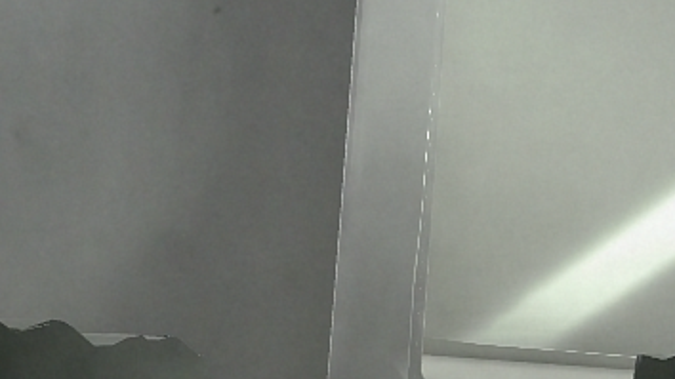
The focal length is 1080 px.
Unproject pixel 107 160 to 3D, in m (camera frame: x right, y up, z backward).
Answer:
(-0.041, 0.005, -0.191)

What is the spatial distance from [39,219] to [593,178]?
99 millimetres

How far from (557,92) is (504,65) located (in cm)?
1.1

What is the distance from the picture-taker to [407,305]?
0.366 feet

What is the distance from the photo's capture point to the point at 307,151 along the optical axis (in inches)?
7.60

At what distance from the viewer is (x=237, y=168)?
0.192 meters

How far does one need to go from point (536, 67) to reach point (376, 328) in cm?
9.6

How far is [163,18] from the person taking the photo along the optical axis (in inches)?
7.67

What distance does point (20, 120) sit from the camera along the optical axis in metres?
0.192

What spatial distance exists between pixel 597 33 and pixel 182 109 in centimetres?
7.6

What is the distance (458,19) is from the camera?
0.194 m

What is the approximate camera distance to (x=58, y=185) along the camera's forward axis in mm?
190

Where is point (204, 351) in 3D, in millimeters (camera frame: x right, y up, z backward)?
(-23, -28, -188)

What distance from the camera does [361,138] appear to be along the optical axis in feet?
0.373

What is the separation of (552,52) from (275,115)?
5.1 cm

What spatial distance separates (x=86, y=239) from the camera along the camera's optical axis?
0.190 meters

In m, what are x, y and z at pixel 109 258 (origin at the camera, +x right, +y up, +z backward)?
(-0.040, -0.012, -0.189)
